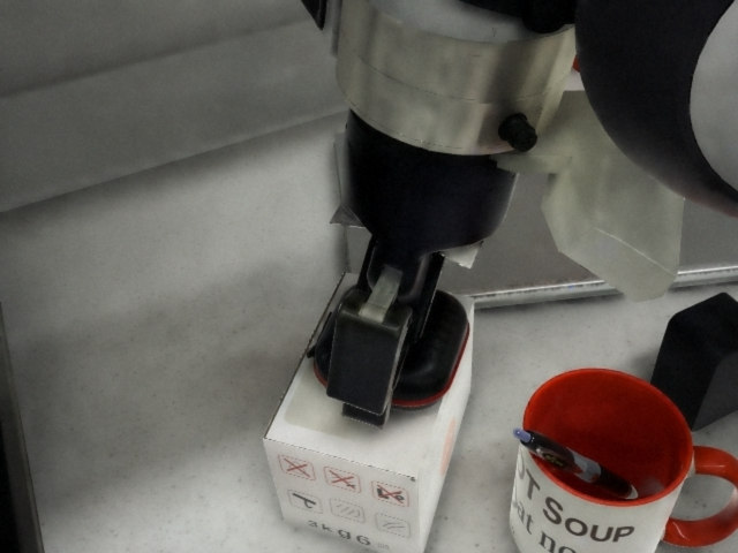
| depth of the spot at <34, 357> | 58.3 cm. |
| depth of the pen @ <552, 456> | 38.0 cm. |
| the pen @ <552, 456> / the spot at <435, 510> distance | 12.0 cm. |
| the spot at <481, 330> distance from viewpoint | 58.1 cm. |
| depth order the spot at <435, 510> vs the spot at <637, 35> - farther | The spot at <435, 510>. |
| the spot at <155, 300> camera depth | 62.0 cm. |
